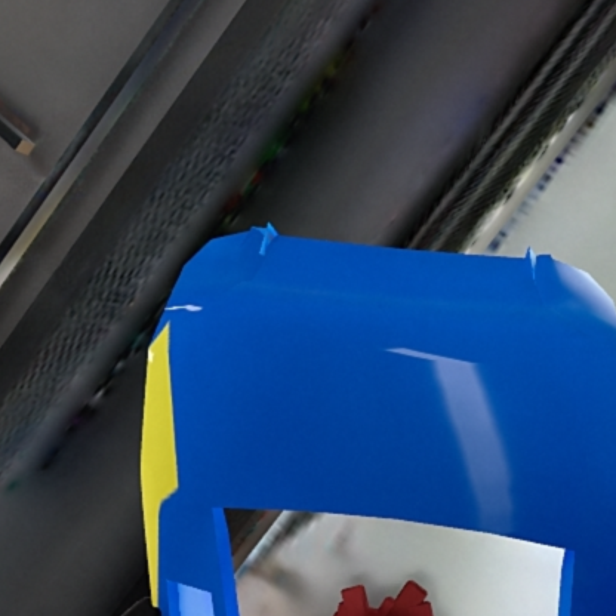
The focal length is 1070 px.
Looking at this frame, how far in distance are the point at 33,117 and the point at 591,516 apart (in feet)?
0.40

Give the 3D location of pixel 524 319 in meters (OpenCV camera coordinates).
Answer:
(0.019, 0.001, 0.095)

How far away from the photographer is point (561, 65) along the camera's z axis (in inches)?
8.93

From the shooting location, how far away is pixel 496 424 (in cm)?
9.5

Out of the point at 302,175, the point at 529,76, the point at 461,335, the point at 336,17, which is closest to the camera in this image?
the point at 461,335

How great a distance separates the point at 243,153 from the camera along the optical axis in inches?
7.09

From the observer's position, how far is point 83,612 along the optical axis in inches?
9.46

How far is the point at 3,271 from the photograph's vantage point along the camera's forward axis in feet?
0.58

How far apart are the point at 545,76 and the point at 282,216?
70mm

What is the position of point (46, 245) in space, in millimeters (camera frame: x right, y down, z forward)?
(-41, -10, 176)

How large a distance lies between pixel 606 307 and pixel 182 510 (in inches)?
1.76

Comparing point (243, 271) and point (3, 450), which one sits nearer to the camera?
point (243, 271)

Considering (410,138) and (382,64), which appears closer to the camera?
(382,64)

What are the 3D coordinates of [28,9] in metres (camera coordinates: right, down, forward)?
(-0.045, -0.049, 0.184)

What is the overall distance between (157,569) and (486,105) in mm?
151

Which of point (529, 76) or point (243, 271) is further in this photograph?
point (529, 76)

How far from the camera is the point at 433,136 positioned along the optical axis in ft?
0.72

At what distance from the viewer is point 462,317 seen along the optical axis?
9.4 cm

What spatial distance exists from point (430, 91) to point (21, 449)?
0.329 ft

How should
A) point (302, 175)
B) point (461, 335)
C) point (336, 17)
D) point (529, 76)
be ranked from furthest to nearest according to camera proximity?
point (529, 76), point (302, 175), point (336, 17), point (461, 335)

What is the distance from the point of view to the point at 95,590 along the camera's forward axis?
238 mm

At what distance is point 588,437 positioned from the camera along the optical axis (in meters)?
0.10

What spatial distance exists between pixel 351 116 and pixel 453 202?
0.148 ft
